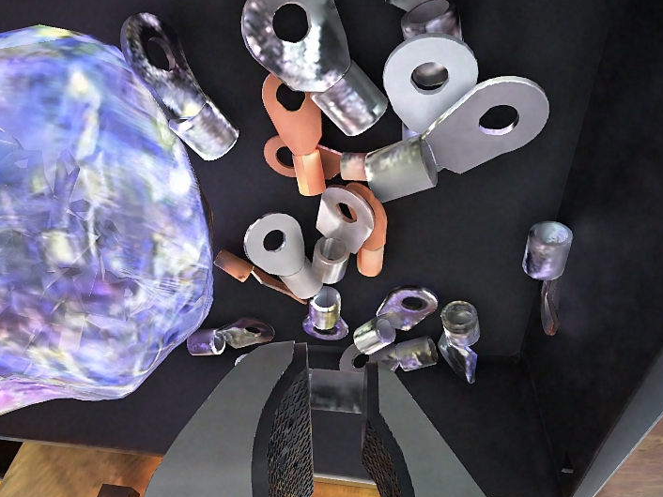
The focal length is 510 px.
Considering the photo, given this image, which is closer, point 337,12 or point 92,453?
point 337,12

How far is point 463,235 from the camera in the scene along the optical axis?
0.183 m

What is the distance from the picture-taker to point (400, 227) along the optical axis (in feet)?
0.603

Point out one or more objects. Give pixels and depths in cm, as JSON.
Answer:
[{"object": "large silver terminal", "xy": [339, 91], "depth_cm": 12.8}, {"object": "copper terminal", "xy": [302, 143], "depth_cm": 14.8}]

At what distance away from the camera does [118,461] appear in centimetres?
29.4

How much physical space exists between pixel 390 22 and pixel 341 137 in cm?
3.8

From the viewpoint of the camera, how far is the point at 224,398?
83 mm

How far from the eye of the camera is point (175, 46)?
136 millimetres

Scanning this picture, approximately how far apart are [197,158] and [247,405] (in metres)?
0.112

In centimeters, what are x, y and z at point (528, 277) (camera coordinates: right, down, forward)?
(7.5, 1.1, 19.4)

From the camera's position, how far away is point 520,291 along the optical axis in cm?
20.1

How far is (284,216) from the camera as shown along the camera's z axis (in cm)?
17.7

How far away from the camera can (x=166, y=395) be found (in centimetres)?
26.0

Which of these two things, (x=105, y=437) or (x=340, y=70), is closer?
(x=340, y=70)

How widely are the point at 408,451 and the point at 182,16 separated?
121 millimetres

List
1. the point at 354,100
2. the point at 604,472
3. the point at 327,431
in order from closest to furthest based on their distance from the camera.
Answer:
the point at 354,100 → the point at 604,472 → the point at 327,431

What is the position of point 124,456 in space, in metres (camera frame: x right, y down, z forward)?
(-0.122, 0.122, 0.296)
